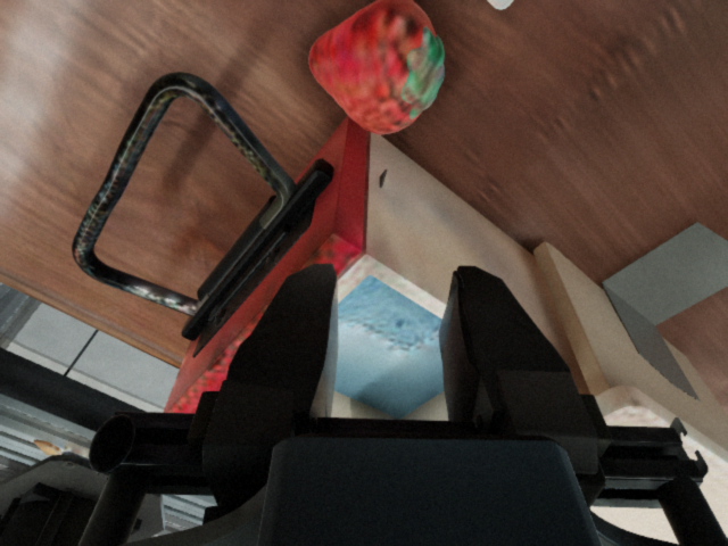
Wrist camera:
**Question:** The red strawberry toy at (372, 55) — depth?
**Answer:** 149mm

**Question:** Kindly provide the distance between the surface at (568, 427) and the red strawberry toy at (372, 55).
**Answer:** 120mm

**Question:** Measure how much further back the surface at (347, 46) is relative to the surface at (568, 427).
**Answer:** 78mm

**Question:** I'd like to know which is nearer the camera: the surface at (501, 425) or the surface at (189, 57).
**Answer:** the surface at (501, 425)

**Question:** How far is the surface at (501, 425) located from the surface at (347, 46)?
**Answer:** 125mm

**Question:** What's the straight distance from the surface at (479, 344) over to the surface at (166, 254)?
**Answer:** 203mm

